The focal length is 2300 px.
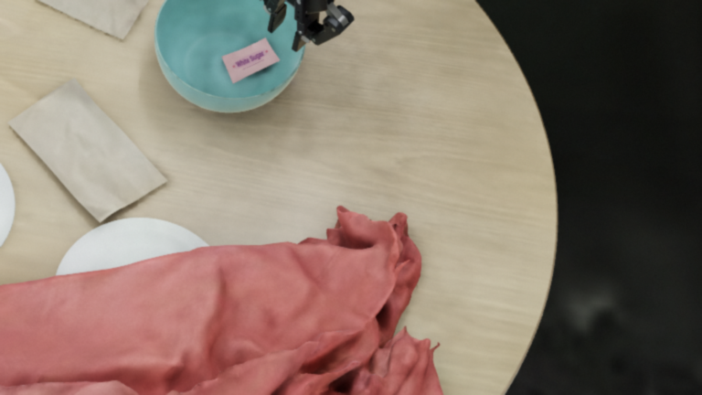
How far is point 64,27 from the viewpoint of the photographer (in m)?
2.625

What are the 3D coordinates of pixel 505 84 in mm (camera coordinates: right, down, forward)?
(181, -132, 2678)

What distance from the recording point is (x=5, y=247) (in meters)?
2.473

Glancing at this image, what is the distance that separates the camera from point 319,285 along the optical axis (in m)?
2.448

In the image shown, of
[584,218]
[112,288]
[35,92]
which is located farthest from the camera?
[584,218]

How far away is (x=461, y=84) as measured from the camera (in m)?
2.669

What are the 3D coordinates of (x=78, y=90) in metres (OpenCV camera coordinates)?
(-0.307, -0.120, 2.583)

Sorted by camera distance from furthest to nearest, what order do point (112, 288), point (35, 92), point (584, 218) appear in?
point (584, 218) → point (35, 92) → point (112, 288)

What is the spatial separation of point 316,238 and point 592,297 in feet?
3.100

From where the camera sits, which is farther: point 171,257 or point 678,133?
point 678,133

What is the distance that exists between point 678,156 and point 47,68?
1.271 metres

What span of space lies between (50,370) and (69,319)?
3.03 inches

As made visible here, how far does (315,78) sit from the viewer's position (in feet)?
8.670

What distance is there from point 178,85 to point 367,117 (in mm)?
229

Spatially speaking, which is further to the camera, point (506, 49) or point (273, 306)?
point (506, 49)

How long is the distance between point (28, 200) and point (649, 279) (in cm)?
121.8

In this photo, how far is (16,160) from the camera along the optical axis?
2.529 metres

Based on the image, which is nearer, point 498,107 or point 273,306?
point 273,306

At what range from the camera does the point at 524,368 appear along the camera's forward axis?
10.868 feet

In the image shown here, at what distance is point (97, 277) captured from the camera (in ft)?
7.944

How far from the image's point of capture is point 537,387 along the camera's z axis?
10.831 feet

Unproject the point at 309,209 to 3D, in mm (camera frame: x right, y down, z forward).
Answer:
(-46, 14, 2554)

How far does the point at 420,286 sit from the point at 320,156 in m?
0.193
